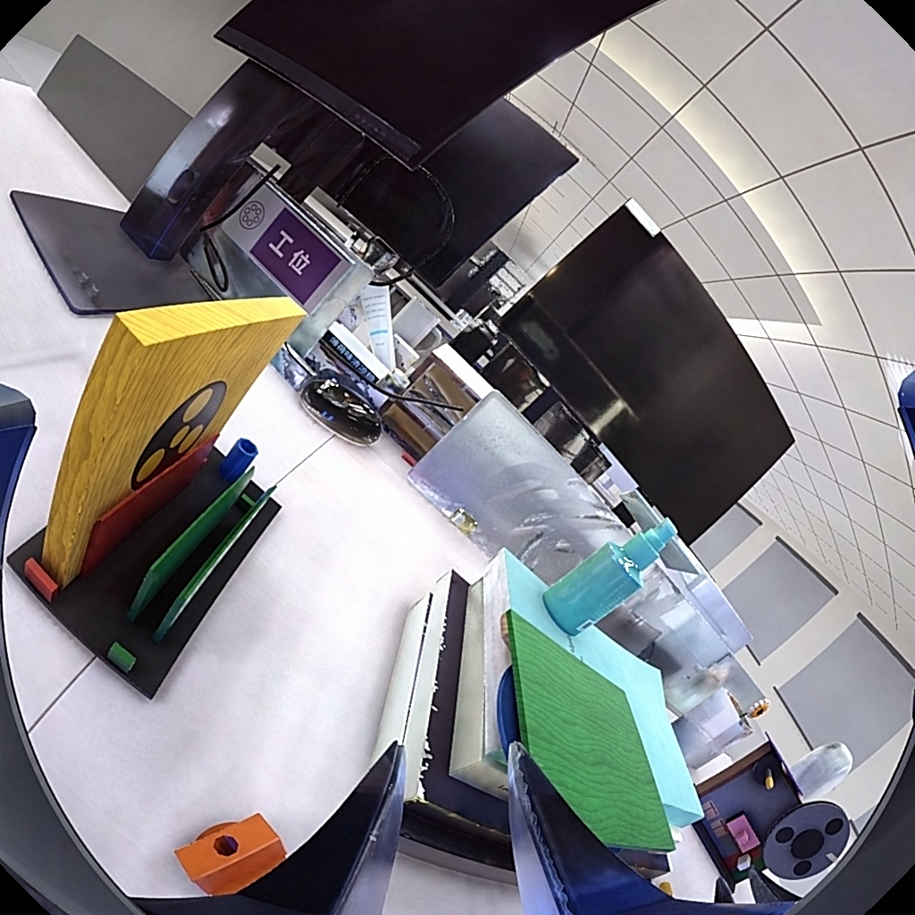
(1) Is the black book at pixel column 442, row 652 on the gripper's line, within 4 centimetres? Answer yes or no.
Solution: no
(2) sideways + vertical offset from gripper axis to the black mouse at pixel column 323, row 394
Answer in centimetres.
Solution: left: 14.9 / up: 9.1
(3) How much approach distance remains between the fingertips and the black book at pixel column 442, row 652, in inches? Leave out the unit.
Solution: 6.2
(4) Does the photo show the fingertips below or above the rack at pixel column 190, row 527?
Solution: below
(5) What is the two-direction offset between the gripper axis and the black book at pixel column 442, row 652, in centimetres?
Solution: left: 0.7 / down: 7.6
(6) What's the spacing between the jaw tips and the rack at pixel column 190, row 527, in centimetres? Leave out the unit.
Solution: 15.0
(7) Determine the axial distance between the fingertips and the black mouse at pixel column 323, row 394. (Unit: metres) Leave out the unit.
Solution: 0.383
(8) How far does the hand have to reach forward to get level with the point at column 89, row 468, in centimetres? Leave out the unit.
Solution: 2.4
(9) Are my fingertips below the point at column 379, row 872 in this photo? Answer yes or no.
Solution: no
